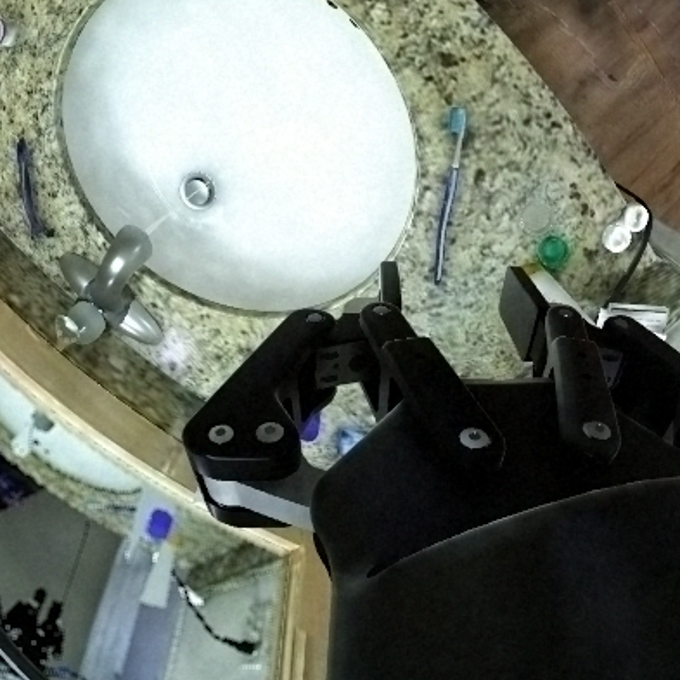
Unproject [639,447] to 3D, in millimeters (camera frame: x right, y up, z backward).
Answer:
(63, -25, -74)

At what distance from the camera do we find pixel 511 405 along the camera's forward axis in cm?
9.0

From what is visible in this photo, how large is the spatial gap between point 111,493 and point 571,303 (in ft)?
1.60

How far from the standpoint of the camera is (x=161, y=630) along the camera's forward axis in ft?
1.09

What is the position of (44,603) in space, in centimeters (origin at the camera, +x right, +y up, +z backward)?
(-26.5, -24.0, -26.8)

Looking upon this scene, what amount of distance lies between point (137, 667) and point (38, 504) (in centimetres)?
17.6

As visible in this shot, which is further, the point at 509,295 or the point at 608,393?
the point at 509,295

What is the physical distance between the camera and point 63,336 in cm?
32.8

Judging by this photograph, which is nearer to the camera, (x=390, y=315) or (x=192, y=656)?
(x=390, y=315)

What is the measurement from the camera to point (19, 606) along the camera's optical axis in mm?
249

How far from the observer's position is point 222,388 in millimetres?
92

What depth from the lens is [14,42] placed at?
29.1cm

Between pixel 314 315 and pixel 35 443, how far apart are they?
407 mm

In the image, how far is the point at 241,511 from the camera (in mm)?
87

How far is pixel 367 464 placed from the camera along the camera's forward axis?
78 millimetres

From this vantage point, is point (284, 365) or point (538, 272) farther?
point (538, 272)

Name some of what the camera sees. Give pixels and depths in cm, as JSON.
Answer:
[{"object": "tap", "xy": [127, 317], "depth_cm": 46.2}]

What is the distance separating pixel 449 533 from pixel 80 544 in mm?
418
